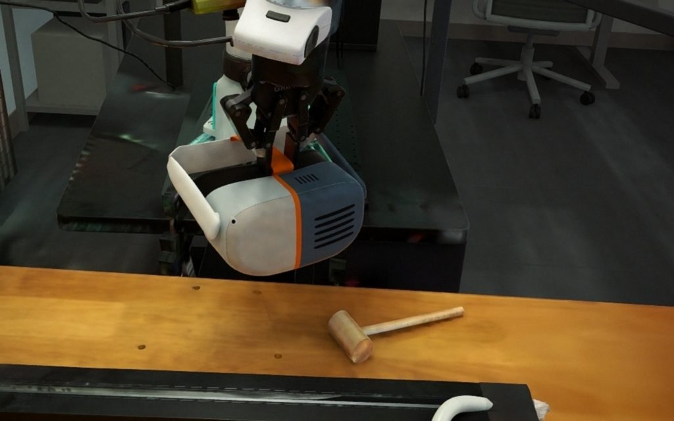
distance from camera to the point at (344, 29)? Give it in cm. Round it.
181
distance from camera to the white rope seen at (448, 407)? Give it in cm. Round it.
75
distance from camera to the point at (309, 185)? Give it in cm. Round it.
84
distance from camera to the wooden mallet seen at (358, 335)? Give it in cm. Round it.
91
